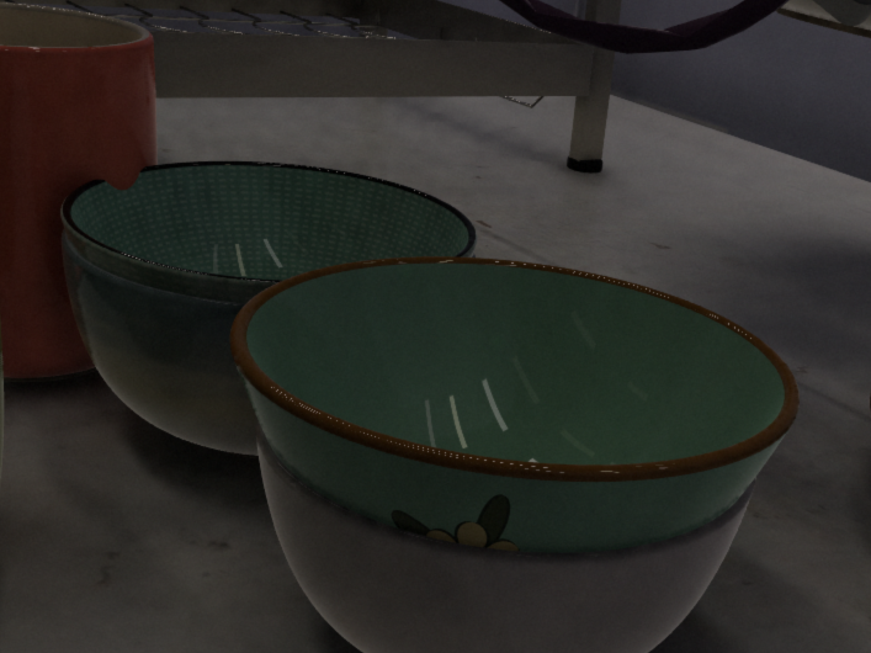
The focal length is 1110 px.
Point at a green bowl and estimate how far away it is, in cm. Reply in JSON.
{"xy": [502, 361], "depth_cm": 29.3}
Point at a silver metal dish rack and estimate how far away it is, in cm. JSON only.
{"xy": [423, 67], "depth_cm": 60.3}
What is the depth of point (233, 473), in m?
0.32
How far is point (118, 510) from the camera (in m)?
0.29
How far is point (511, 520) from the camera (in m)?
0.20
